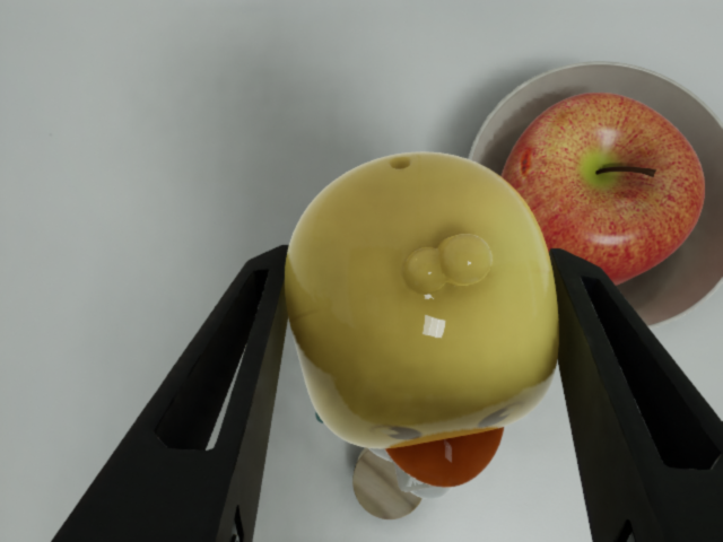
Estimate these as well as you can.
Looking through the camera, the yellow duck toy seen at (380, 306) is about 9.1cm away.
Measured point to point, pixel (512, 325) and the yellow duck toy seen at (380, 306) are 2.1cm apart.
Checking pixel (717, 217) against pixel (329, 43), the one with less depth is pixel (717, 217).
